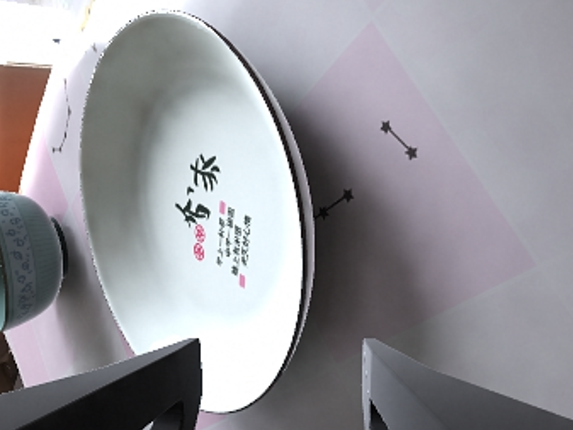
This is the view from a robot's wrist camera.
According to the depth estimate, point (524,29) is 0.126 m from the camera.
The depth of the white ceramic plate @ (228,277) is 0.228 m.
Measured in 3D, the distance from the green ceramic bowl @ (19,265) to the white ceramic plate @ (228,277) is 0.200 m.
